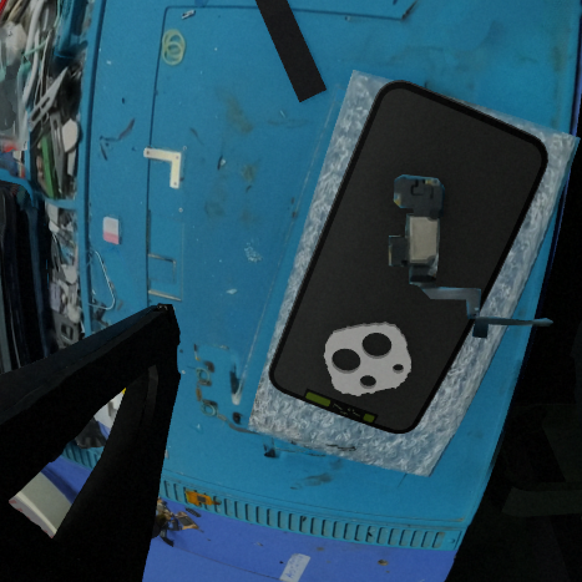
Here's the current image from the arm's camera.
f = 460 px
how far away is the bubble wrap bag @ (471, 368) from the camera in this shot
a: 15.7 inches b: 7.5 inches
Answer:
b
how far away is point (35, 294) from the camera in this shot
a: 13.5 inches b: 8.7 inches
Answer:
b
how far away is the black phone screen @ (344, 254) from the camera in this shot
a: 7.1 inches b: 12.5 inches c: 39.3 inches d: 22.2 inches
Answer:
a
